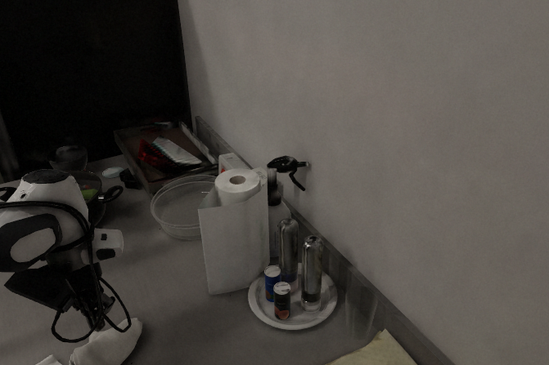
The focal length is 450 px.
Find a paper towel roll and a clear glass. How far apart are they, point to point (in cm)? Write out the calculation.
Paper towel roll: pixel (248, 242), depth ≈ 112.7 cm
Clear glass: pixel (358, 306), depth ≈ 108.4 cm
Gap in the image plane ≈ 30.8 cm
Depth gap = 112.7 - 108.4 = 4.3 cm
Straight-line distance = √(gap in the image plane² + depth gap²) = √(30.8² + 4.3²) = 31.1 cm
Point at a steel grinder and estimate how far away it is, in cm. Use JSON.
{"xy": [314, 254], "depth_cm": 102.6}
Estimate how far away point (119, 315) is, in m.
1.120
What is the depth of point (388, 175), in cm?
91.8
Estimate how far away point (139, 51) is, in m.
1.734
